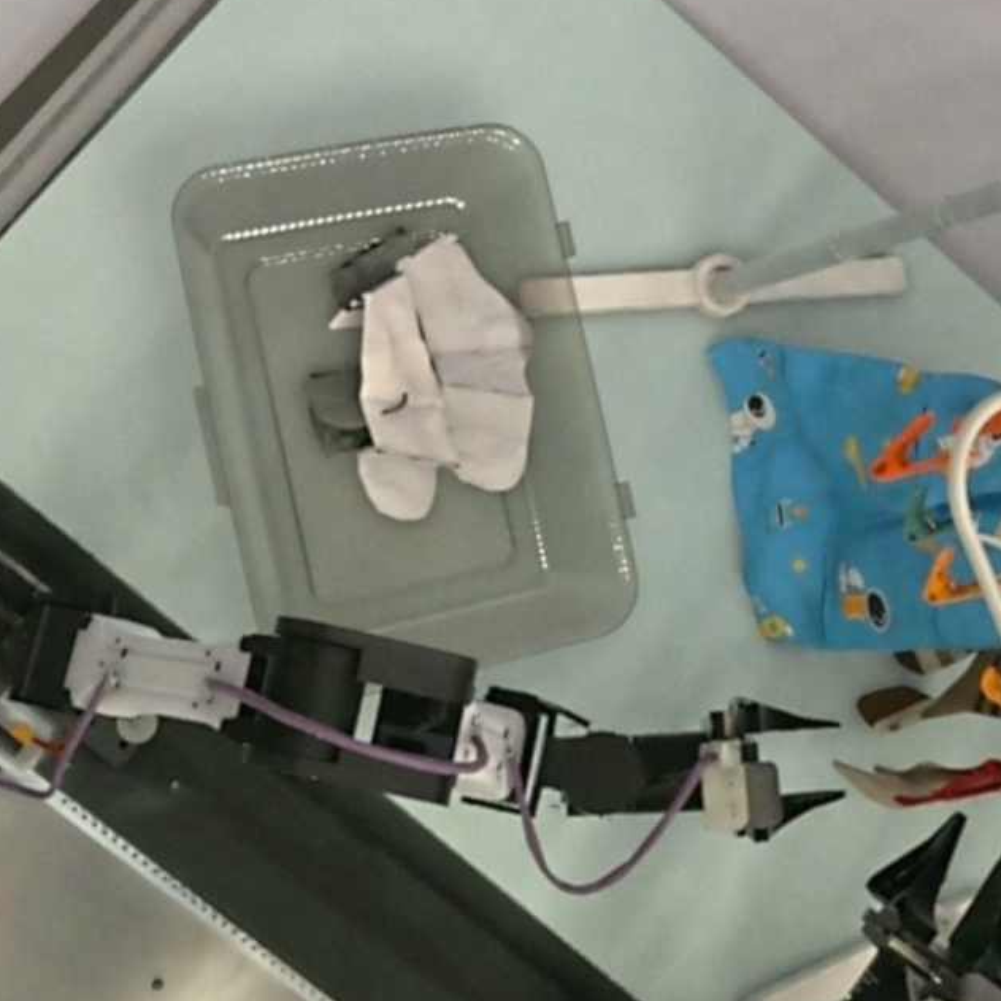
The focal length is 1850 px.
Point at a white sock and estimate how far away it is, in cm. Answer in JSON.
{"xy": [384, 337], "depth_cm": 147.4}
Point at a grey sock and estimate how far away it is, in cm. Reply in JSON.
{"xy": [325, 406], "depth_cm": 146.7}
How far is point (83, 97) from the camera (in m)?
1.526
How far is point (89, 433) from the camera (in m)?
1.461
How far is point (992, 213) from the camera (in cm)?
121.5
